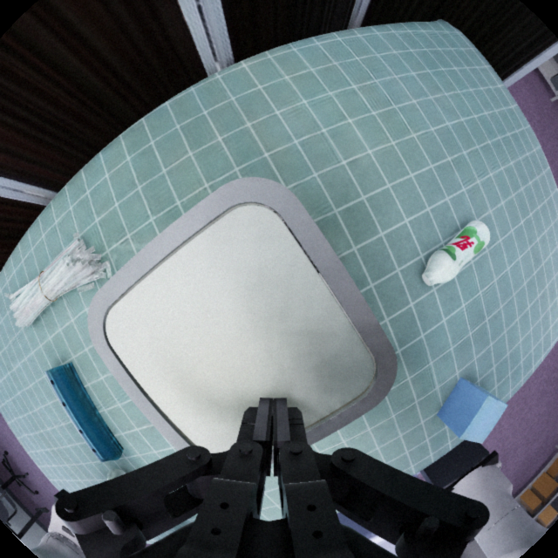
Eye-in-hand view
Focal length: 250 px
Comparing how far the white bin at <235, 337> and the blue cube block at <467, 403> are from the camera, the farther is the blue cube block.
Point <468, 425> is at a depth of 23.1 centimeters.
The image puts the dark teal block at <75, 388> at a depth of 27.4 centimeters.
